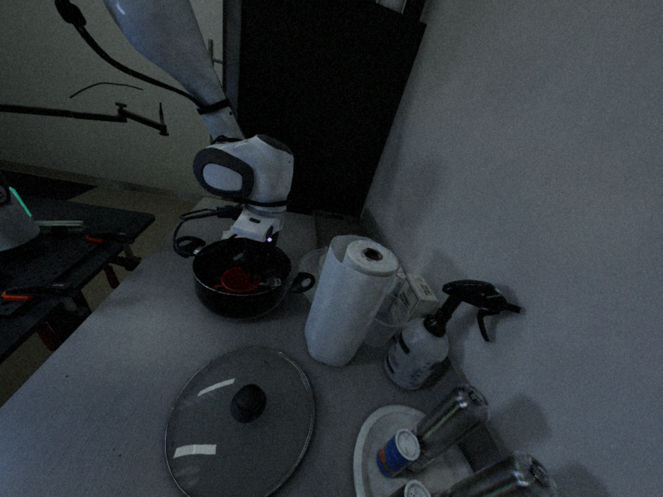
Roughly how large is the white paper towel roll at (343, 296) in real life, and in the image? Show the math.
True size: about 30.5 cm
Edges: (313, 358), (372, 240)
Size in the image = sqrt((372 - 313)^2 + (358 - 240)^2) = 132 px
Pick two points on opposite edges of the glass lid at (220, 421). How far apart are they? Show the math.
True size: about 24.4 cm
Edges: (167, 421), (313, 421)
Size in the image = 313 - 167 = 146 px
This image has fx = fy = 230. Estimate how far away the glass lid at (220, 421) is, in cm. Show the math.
Depth = focal length * true size / size in the image = 230 * 24.4 / 146 = 38.4 cm
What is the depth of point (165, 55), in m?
0.35
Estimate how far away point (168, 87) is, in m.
0.41
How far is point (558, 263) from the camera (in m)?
0.36
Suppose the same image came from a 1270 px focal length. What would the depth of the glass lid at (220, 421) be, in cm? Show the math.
Depth = focal length * true size / size in the image = 1270 * 24.4 / 146 = 212.2 cm
